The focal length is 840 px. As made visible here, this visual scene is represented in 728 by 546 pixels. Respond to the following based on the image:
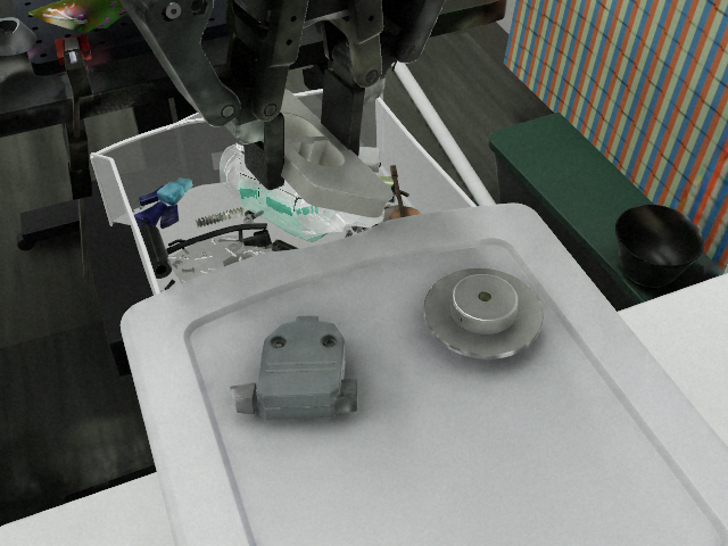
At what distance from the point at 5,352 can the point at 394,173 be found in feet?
4.258

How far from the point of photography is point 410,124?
2046 mm

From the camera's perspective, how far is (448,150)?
6.314 feet

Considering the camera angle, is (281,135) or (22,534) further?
(22,534)

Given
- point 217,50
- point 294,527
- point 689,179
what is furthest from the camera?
point 689,179

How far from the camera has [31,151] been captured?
1968mm

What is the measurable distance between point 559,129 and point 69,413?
3.615 feet

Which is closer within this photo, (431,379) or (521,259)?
(431,379)

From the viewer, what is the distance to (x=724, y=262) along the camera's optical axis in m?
1.442

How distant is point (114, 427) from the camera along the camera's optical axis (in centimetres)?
143.0

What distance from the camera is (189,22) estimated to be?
0.271 metres

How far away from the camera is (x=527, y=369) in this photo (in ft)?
1.002

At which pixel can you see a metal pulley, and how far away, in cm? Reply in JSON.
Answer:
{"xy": [490, 302], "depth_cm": 30.6}

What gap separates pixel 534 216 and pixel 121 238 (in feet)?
4.258

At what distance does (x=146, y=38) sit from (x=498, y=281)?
0.153 meters

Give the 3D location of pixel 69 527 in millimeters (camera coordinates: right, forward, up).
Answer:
(-157, 447, -136)

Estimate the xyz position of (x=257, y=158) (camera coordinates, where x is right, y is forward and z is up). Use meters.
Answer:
(-0.044, 0.345, 0.047)

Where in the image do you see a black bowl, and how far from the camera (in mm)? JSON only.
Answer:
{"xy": [653, 228], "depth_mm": 1454}

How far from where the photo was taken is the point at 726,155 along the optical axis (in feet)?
4.531

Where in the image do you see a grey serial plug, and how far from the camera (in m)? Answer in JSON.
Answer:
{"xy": [295, 374], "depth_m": 0.284}
